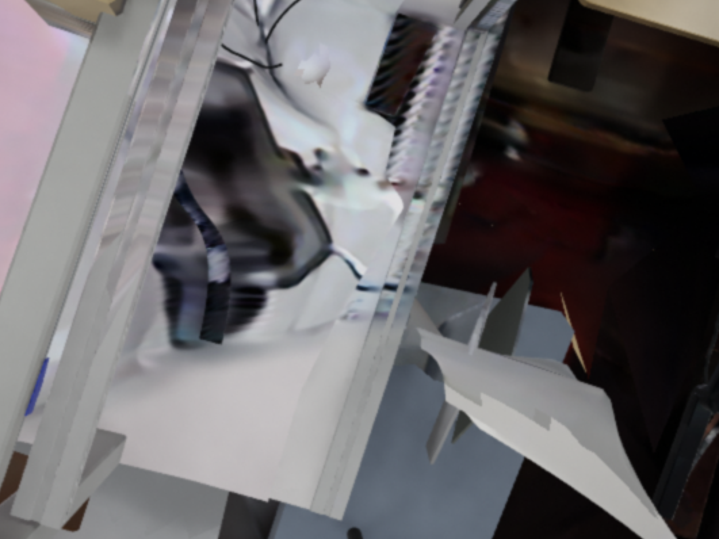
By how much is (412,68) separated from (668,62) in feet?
2.90

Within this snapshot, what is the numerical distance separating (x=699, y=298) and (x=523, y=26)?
1.881 ft

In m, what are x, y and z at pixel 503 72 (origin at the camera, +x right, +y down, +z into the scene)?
(0.252, -0.346, 2.082)

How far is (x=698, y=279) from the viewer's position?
2.11 metres

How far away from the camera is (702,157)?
2107mm

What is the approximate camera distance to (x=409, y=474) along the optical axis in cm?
192.9

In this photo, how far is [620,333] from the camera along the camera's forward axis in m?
2.10

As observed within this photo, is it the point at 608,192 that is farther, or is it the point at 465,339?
the point at 608,192

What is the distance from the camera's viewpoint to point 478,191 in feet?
6.83

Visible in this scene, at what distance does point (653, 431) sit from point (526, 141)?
1.842 feet

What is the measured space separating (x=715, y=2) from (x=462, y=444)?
869 millimetres

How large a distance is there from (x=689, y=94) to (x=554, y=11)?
28.1 centimetres

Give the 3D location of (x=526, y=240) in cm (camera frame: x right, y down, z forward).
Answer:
(29.3, -5.1, 209.0)

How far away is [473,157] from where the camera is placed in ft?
6.83

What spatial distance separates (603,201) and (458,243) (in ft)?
0.88

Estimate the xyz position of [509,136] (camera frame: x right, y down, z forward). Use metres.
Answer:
(0.264, -0.234, 2.085)

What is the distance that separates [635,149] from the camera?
2.10 m

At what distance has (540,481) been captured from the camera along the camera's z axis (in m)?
2.10

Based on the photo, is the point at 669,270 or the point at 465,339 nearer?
the point at 465,339

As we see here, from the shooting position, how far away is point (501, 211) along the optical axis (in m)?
2.09
